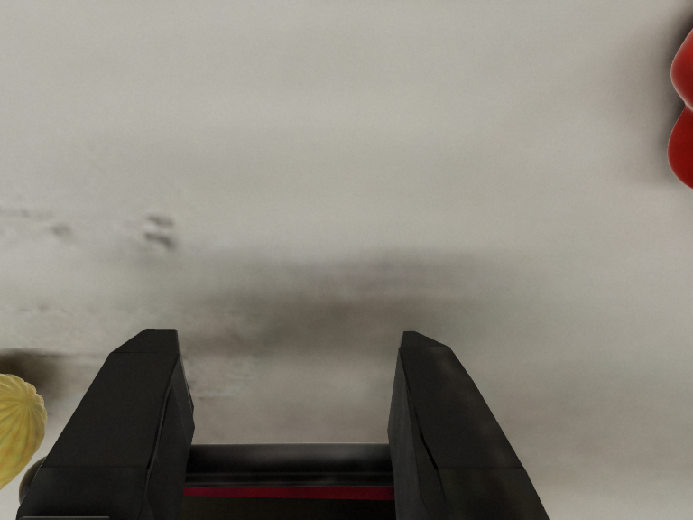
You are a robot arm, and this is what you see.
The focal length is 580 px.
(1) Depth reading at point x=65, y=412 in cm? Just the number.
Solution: 17.0
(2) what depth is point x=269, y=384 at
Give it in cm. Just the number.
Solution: 16.5
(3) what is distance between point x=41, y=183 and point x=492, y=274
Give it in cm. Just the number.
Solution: 10.4
